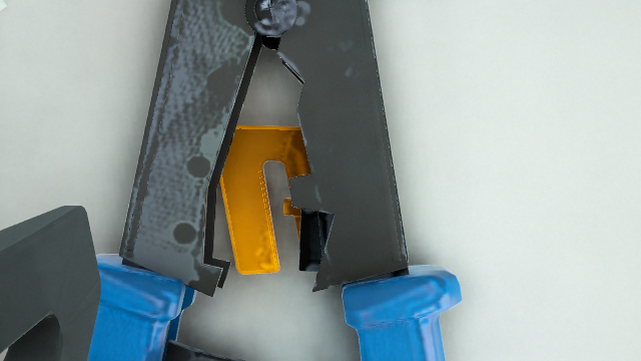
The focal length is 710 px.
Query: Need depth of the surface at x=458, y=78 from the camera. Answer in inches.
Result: ~6.8 inches.
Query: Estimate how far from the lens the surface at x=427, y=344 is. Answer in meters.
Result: ~0.152 meters.
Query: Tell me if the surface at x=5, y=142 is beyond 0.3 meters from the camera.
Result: No.
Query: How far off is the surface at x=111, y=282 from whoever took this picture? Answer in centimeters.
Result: ~15.2 centimeters.
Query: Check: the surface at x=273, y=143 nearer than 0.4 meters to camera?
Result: Yes.
